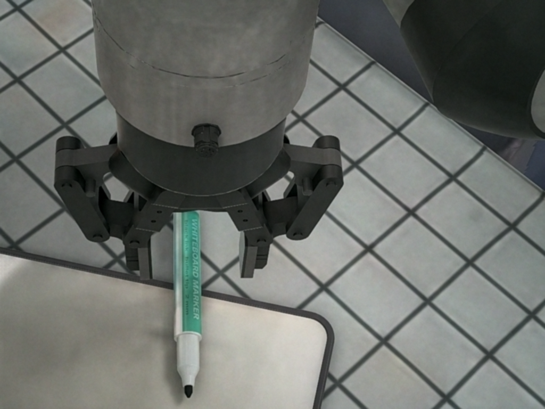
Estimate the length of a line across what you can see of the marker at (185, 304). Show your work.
Physical size ~ 1.5 cm
Edges: (174, 304), (201, 304)
Size in the image = 201 - 174 = 27 px
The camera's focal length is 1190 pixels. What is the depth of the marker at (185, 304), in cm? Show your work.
Depth = focal length * physical size / size in the image = 1190 * 1.5 / 27 = 66.1 cm
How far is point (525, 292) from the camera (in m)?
0.700
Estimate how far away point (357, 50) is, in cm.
78.9
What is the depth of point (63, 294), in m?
0.674
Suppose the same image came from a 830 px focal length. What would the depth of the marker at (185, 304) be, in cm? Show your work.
Depth = focal length * physical size / size in the image = 830 * 1.5 / 27 = 46.1 cm
